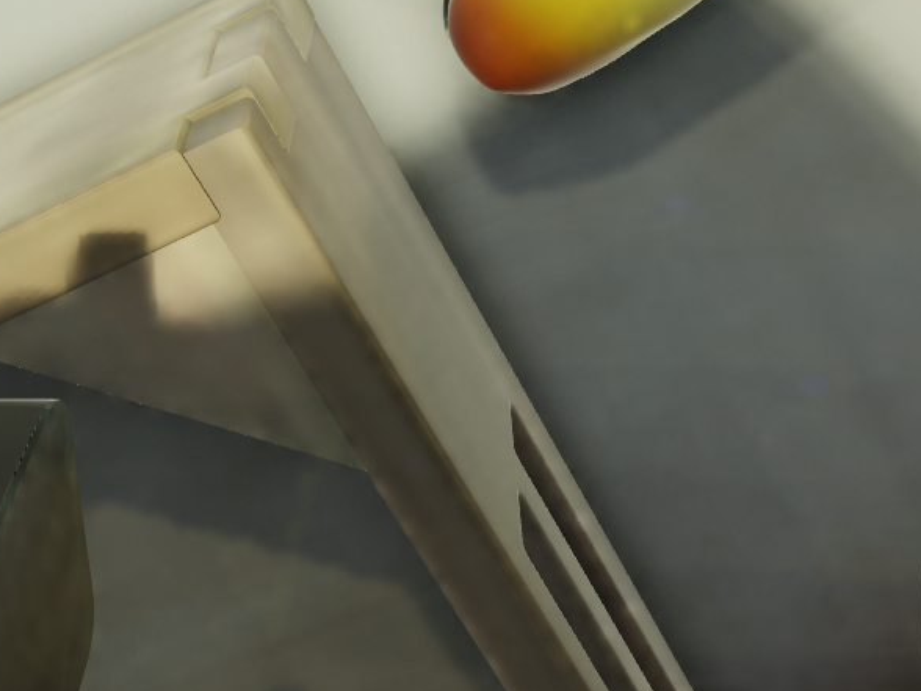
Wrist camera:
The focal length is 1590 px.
Give the depth of the spot at (171, 558) relative to the camera.

About 23.9cm.

Is the spot at (171, 558) further left than the gripper is?

Yes.

